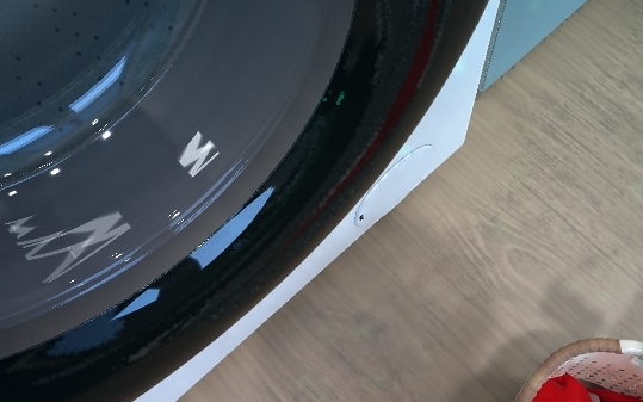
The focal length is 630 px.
Prompt: How far apart are point [594, 267] and the washing machine filter cover near [405, 179] in real space, point to point? [cm]
Response: Approximately 22.7 cm.

Prompt: How far apart are point [255, 292] and point [376, 55] in real space, point to point? [cm]
Response: 18.8 cm

Prompt: In this photo, does point [506, 259] lie less than 120 cm from the point the shot was taken from?
Response: yes

Prompt: Can you tell how far point [255, 292] is from the camera? [cm]
Response: Approximately 44.4 cm.

Prompt: Please report the distance between the lens and the washing machine filter cover near [405, 179]. [cm]
Response: Estimated at 64.1 cm.

Prompt: What's the z-distance of point [105, 347] from the camera? [cm]
Response: Somewhere near 37.8 cm.

Prompt: Tell me the distance between the camera and point [376, 55]. [cm]
Response: I'd estimate 35.3 cm.

Prompt: For this image, determine the depth of point [594, 267]. [cm]
Response: Around 67.2 cm.

